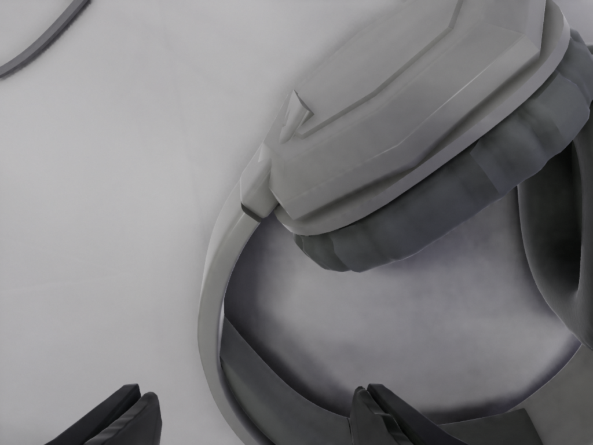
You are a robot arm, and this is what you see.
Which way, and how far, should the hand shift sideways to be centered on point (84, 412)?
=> left 8.4 centimeters
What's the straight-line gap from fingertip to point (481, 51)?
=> 9.9 centimeters
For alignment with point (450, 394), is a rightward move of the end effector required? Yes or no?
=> yes
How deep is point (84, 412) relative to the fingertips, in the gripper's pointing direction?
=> 7.1 centimeters
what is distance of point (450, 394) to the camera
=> 27.7 centimeters
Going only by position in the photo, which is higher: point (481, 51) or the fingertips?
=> point (481, 51)
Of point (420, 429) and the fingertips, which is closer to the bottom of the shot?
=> point (420, 429)
